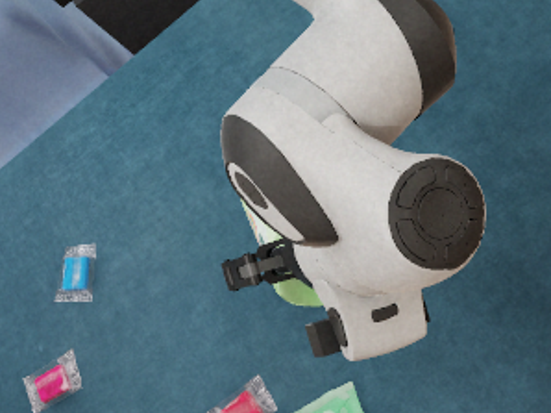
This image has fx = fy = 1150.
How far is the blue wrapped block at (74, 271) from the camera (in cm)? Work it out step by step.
True size ~ 6.4 cm
Edge pixels: (72, 301), (77, 246)
Apparent size = sqrt((77 - 72)**2 + (301 - 246)**2) = 55 px
Distance from the camera = focal length * true size / apparent size = 1150 * 6.4 / 55 = 133.8 cm
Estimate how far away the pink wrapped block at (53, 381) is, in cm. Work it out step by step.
True size ~ 6.6 cm
Edge pixels: (28, 396), (77, 368)
Apparent size = sqrt((77 - 28)**2 + (396 - 368)**2) = 56 px
Distance from the camera = focal length * true size / apparent size = 1150 * 6.6 / 56 = 135.5 cm
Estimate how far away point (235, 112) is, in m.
0.745
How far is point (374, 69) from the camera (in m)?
0.739
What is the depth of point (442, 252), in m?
0.704
